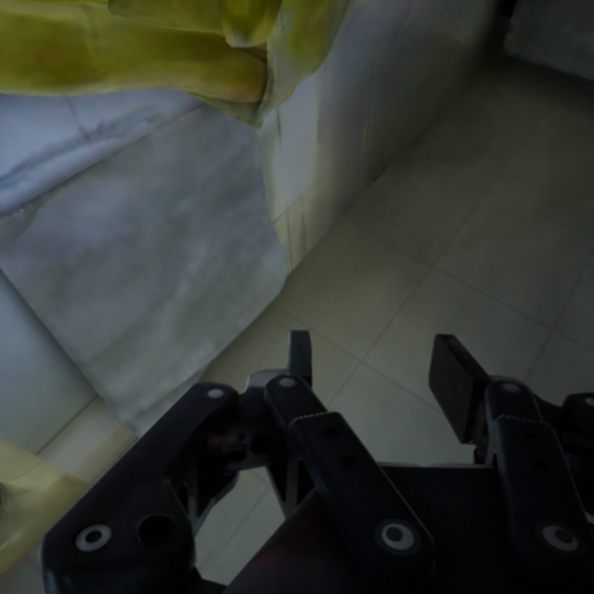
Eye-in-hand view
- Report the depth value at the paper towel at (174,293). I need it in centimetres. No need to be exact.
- 25cm
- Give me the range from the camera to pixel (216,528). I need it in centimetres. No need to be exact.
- 29cm
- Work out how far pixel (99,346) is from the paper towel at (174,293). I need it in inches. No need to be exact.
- 2in
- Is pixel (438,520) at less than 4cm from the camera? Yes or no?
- no
